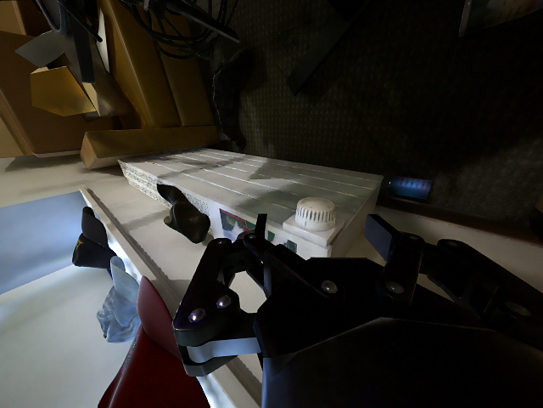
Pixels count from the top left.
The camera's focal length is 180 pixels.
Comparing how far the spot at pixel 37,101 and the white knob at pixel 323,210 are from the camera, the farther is the spot at pixel 37,101.
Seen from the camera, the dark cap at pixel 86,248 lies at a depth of 59.7 cm.
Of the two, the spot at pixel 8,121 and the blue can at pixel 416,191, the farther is the spot at pixel 8,121.
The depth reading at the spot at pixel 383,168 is 69.9 cm.
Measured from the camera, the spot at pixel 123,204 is 69.5 cm away.
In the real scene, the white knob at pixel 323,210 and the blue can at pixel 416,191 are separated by 54.3 cm, point to point.
